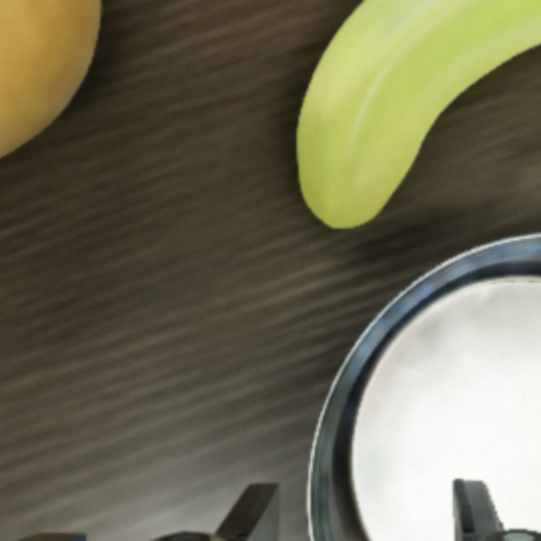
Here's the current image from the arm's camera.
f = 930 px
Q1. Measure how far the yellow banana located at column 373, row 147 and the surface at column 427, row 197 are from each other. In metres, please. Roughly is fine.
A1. roughly 0.03 m

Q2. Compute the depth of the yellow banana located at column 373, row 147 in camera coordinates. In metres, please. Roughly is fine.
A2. roughly 0.18 m

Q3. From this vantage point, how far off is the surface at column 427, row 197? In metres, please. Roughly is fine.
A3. roughly 0.21 m

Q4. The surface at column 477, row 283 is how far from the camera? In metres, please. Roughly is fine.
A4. roughly 0.21 m

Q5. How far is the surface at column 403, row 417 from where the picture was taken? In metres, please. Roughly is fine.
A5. roughly 0.21 m

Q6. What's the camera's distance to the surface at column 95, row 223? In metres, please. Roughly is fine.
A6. roughly 0.21 m

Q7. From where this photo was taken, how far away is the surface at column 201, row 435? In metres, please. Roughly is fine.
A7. roughly 0.21 m

